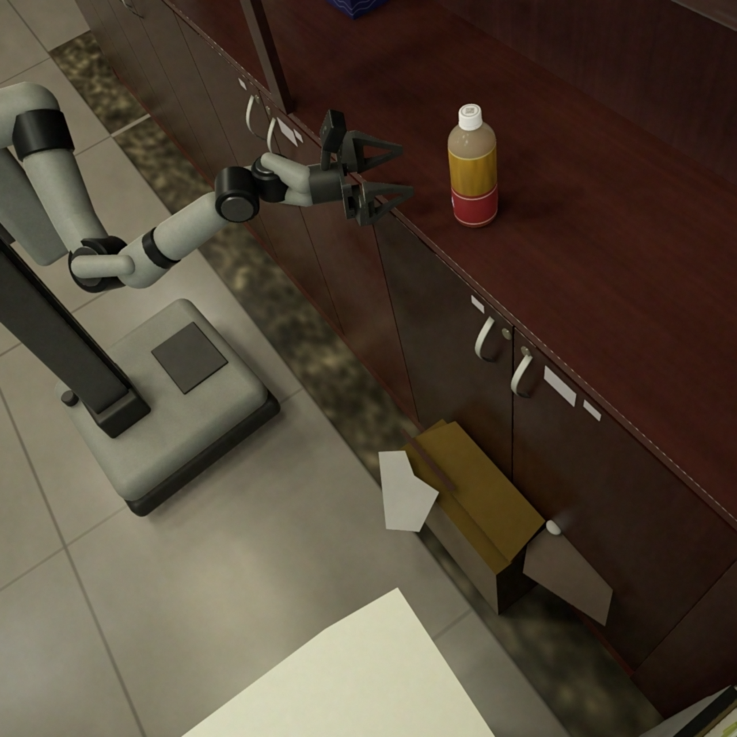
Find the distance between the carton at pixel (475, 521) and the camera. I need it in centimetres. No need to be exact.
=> 141 centimeters
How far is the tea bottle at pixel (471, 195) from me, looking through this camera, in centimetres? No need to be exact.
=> 99 centimeters
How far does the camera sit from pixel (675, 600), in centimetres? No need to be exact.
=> 104 centimeters
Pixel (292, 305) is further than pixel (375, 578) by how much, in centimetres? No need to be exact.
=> 52 centimeters
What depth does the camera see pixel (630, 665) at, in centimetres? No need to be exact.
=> 146 centimeters
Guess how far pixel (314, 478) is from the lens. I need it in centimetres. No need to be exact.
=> 192 centimeters
